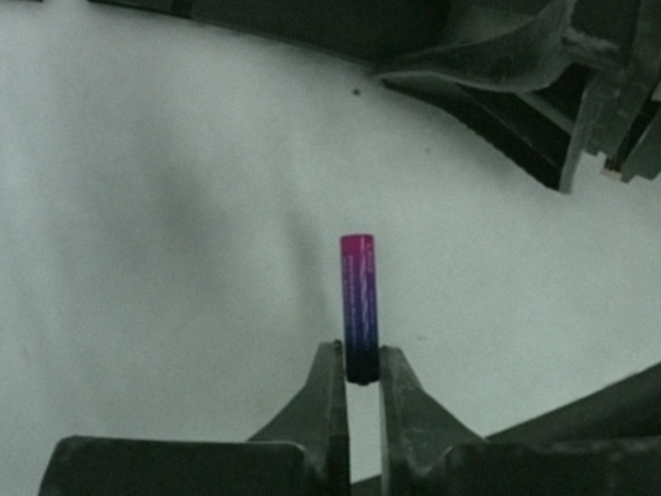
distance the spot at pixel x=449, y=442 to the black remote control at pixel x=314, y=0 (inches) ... 6.4
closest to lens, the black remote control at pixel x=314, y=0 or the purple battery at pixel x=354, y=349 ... purple battery
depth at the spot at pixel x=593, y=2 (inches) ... 2.8
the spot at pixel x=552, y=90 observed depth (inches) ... 4.1
